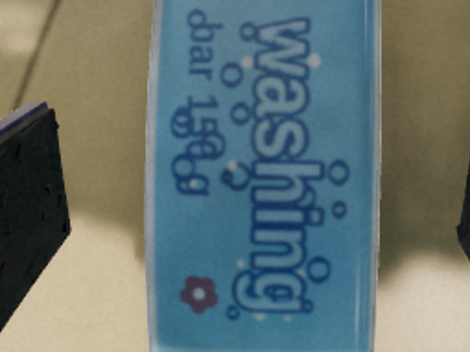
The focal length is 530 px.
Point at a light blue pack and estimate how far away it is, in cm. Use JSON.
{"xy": [264, 56], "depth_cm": 10.8}
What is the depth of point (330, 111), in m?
0.108
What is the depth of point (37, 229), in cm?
7.8
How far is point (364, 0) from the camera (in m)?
0.110
